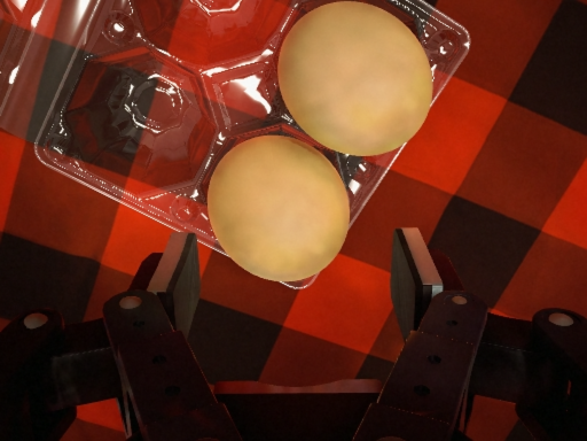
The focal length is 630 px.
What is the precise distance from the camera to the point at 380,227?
0.256 m

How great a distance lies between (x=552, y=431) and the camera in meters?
0.129

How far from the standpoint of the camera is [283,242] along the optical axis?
0.180 metres

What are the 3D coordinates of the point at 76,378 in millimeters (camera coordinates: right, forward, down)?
(-46, 133, 33)

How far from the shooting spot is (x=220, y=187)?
19.5 centimetres

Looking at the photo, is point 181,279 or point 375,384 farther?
point 181,279

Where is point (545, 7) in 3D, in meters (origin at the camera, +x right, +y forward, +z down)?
(0.088, 0.223, -0.075)

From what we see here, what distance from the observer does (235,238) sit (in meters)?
0.187

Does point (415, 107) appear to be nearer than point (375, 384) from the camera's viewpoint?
No

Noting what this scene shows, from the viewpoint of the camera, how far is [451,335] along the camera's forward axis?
12.7cm

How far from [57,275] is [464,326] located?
186 mm

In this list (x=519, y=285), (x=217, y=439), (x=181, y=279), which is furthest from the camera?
(x=519, y=285)

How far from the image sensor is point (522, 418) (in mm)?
138

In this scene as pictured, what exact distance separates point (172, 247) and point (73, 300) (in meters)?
0.119

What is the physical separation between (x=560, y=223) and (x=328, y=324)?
0.104 metres

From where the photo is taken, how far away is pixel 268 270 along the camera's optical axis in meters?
0.186

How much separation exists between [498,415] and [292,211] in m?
0.175
